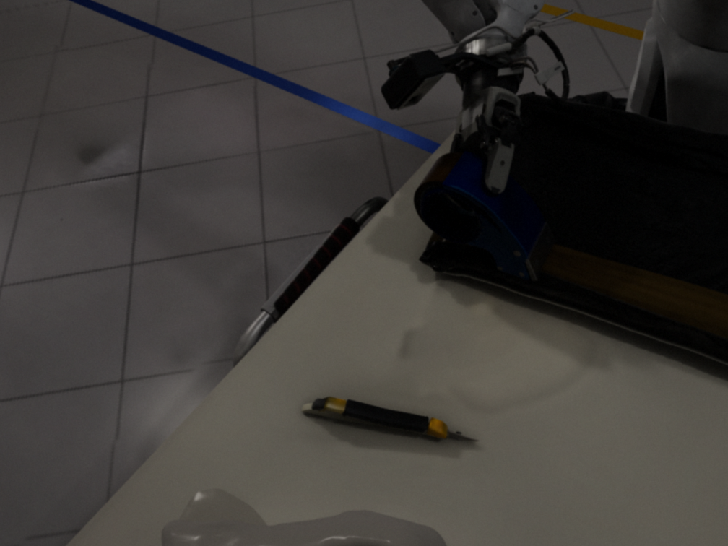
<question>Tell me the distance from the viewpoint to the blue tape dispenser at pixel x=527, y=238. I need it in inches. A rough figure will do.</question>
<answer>30 inches</answer>
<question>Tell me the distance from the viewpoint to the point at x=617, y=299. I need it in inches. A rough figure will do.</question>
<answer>30 inches</answer>
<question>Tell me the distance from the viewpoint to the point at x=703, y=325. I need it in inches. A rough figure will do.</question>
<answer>29 inches</answer>
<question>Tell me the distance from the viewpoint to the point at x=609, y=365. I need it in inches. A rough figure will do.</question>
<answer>30 inches</answer>
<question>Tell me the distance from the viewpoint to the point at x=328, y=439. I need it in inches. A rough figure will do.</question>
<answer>30 inches</answer>
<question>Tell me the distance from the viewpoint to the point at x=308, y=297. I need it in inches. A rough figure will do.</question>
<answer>34 inches</answer>
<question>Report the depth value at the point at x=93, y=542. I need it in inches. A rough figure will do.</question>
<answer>28 inches</answer>
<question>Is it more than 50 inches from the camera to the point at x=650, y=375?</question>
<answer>Nope</answer>
